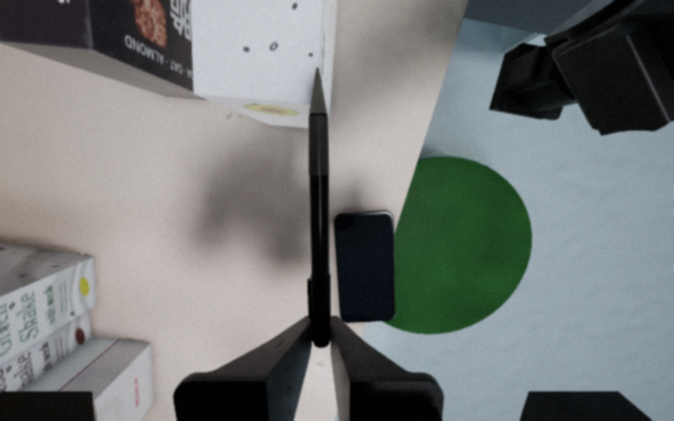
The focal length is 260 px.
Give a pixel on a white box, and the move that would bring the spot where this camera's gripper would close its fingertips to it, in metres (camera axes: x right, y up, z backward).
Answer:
[77,362], offset (-0.310, -0.121, -0.167)

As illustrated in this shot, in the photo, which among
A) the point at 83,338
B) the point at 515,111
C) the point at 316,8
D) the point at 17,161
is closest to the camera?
the point at 316,8

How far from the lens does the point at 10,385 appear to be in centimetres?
27.0

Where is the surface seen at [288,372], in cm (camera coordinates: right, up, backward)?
(-1.9, -6.2, -10.1)

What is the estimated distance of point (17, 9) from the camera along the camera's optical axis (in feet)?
0.469

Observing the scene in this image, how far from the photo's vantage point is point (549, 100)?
239 mm

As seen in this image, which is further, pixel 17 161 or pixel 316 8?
pixel 17 161

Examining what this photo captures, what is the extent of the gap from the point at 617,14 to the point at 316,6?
0.175 meters

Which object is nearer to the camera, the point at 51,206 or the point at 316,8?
the point at 316,8

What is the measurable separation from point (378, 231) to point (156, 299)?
30.9cm

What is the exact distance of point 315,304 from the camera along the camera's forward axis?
5.45 inches

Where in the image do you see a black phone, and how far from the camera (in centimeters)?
(355, 233), 32.0 centimeters

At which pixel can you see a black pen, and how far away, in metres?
[320,333], 0.141 metres

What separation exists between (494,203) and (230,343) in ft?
2.098

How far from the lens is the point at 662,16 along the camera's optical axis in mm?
129

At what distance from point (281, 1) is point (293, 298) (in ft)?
1.024

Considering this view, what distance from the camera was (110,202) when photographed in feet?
1.053

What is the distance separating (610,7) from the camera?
15.5cm

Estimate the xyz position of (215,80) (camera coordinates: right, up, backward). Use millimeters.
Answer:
(-64, 69, -138)

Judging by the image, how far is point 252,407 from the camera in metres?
0.081
